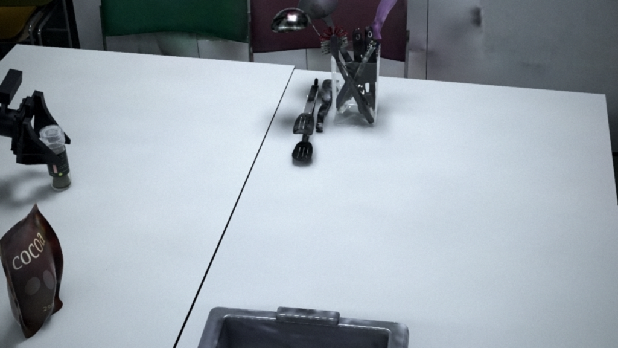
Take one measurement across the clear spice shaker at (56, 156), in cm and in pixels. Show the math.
True span ≈ 14.0 cm
Edge pixels: (49, 125), (64, 189)
Span in the image = sqrt((64 - 49)^2 + (189 - 125)^2) = 66 px
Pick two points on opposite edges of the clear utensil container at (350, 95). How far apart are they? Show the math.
True span ≈ 10.2 cm
Edge pixels: (331, 84), (378, 84)
Span in the image = 378 - 331 = 47 px
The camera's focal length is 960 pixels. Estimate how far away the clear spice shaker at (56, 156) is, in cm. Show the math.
Distance = focal length * true span / span in the image = 960 * 14.0 / 66 = 203.6 cm
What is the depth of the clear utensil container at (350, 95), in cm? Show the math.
Distance = focal length * true span / span in the image = 960 * 10.2 / 47 = 208.3 cm
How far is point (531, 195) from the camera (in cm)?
193.7
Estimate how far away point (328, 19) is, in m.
2.129
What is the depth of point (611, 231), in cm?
183.7
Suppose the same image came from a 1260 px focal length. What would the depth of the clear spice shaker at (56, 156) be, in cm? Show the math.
Distance = focal length * true span / span in the image = 1260 * 14.0 / 66 = 267.3 cm
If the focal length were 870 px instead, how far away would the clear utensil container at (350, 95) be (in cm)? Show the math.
Distance = focal length * true span / span in the image = 870 * 10.2 / 47 = 188.8 cm
